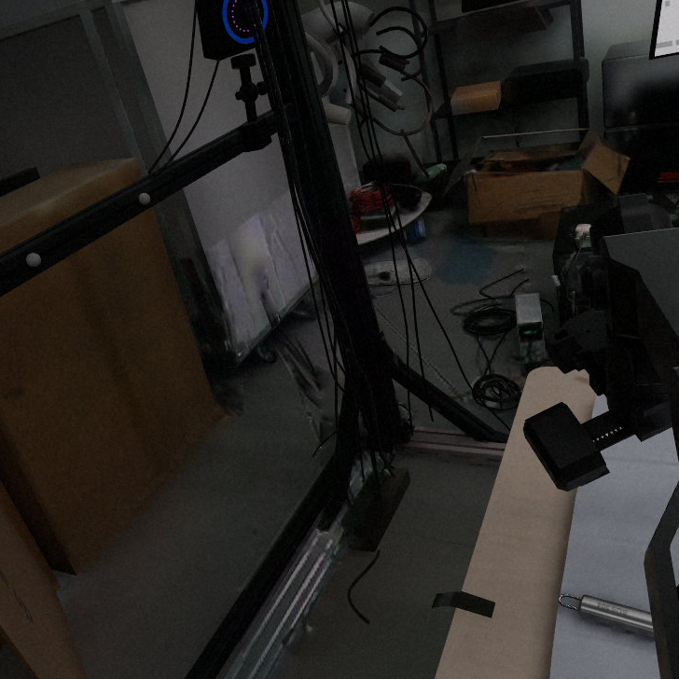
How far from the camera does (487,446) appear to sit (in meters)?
1.801

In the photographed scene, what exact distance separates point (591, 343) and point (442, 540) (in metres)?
1.181

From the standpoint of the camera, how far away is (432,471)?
1824 millimetres

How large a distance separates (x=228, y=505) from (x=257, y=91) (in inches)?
45.25

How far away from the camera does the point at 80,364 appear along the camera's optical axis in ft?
5.798

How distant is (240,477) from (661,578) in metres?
1.859

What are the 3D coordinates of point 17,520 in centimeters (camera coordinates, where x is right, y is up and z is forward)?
(-81.1, -45.6, 163.7)

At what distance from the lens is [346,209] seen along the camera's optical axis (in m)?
1.673

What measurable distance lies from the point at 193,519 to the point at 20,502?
1.506ft

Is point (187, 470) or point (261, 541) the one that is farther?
point (187, 470)

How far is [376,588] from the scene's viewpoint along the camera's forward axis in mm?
1532

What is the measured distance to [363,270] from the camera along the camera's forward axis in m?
1.748

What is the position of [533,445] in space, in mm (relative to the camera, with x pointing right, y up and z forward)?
(156, -85, 537)

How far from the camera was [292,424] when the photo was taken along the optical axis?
85.10 inches

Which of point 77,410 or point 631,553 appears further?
point 77,410

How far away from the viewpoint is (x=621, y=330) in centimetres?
37.9

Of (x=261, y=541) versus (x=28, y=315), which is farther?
(x=261, y=541)

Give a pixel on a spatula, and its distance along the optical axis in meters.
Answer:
[631,618], 0.612 meters
